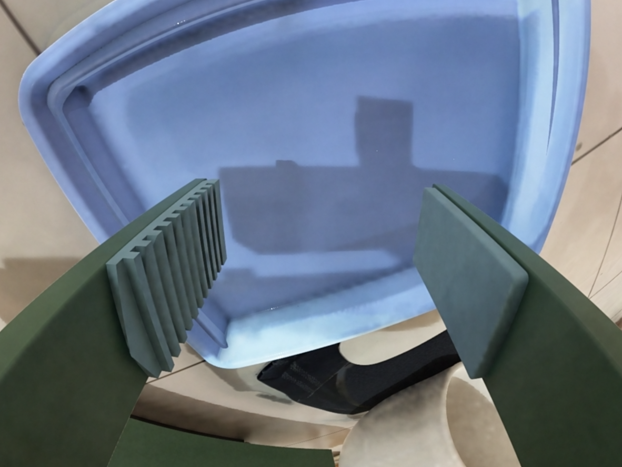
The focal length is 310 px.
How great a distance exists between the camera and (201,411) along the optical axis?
37.7 centimetres

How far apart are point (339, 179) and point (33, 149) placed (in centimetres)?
18.4

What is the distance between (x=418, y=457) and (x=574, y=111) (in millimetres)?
335

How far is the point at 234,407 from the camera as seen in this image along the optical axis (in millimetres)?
377

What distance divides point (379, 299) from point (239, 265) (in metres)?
0.10

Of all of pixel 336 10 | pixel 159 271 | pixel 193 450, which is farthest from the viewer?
pixel 193 450

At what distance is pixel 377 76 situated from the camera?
0.13 meters

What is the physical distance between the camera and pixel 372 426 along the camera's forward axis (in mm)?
344

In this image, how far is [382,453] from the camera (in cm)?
29.7

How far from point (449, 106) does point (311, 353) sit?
0.801 ft

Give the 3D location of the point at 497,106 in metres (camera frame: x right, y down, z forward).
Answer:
(0.107, -0.074, 0.148)

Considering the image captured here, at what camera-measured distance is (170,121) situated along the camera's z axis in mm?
128

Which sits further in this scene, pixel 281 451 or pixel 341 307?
pixel 281 451

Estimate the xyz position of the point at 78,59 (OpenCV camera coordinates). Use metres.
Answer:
(-0.089, -0.065, 0.083)

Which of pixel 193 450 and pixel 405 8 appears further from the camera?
pixel 193 450

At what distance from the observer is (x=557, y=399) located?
2.7 cm

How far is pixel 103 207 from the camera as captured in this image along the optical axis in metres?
0.12

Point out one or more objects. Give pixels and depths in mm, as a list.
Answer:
- blue plastic tray (64, 82): 87 mm
